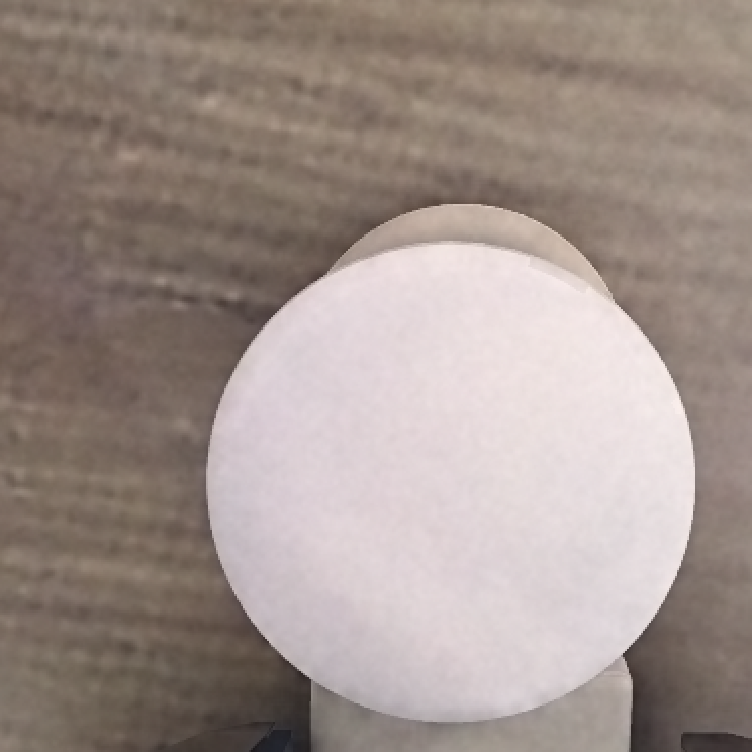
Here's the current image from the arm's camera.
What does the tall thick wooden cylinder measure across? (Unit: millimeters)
29 millimeters.
